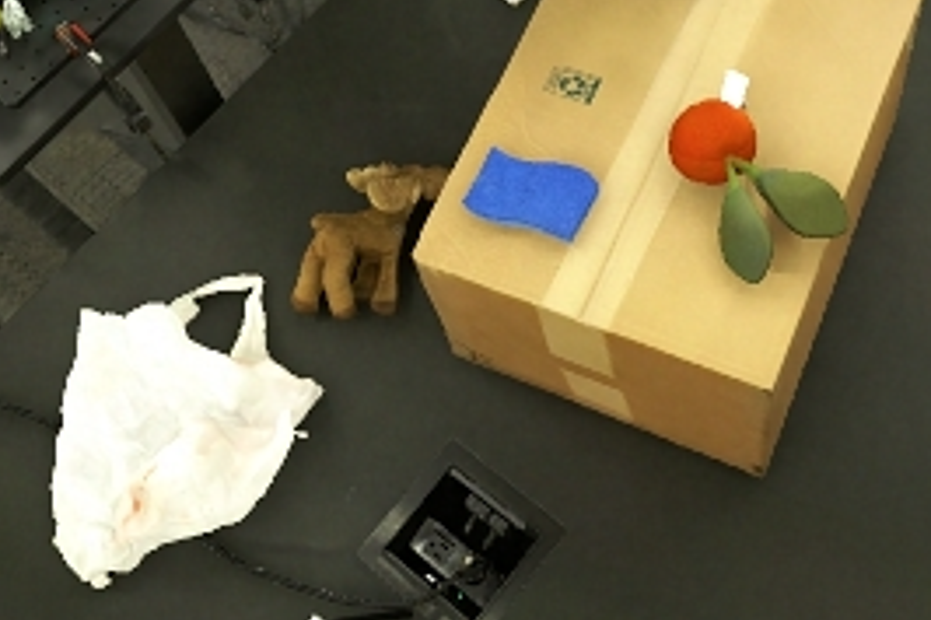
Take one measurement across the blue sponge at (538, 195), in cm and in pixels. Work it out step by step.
True size ≈ 11.6 cm
Opposite edges: (476, 177), (590, 210)
Size in pixels = sqrt((590 - 476)^2 + (210 - 177)^2) = 119 px
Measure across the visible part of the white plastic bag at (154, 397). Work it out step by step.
True size ≈ 26.5 cm
Opposite edges: (114, 315), (218, 528)
Size in pixels = sqrt((218 - 114)^2 + (528 - 315)^2) = 237 px
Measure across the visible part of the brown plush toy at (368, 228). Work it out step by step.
True size ≈ 18.9 cm
Opposite edges: (335, 314), (393, 165)
Size in pixels = sqrt((393 - 335)^2 + (314 - 165)^2) = 160 px
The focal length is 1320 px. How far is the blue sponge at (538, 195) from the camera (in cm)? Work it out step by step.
Distance = focal length * true size / size in pixels = 1320 * 11.6 / 119 = 128.7 cm
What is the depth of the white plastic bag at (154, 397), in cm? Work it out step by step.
Distance = focal length * true size / size in pixels = 1320 * 26.5 / 237 = 147.6 cm
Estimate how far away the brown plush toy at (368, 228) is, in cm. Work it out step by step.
Distance = focal length * true size / size in pixels = 1320 * 18.9 / 160 = 155.9 cm
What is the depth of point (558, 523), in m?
1.381
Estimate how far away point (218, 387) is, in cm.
140.3
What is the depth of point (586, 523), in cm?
137.8
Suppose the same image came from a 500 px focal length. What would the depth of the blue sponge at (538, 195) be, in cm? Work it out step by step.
Distance = focal length * true size / size in pixels = 500 * 11.6 / 119 = 48.7 cm
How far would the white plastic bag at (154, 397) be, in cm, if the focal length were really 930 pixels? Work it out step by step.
Distance = focal length * true size / size in pixels = 930 * 26.5 / 237 = 104.0 cm
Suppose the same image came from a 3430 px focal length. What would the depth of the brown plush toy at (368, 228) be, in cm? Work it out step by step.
Distance = focal length * true size / size in pixels = 3430 * 18.9 / 160 = 405.2 cm
